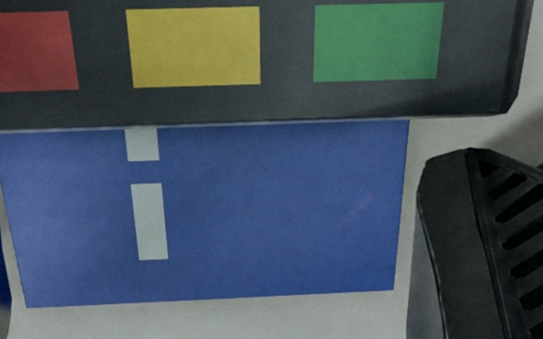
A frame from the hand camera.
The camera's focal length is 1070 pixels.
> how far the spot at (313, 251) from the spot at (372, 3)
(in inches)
2.0 inches.
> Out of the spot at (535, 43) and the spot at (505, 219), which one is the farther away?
The spot at (535, 43).
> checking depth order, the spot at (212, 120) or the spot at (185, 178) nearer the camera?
The spot at (212, 120).
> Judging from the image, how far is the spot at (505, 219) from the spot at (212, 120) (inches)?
1.4 inches.
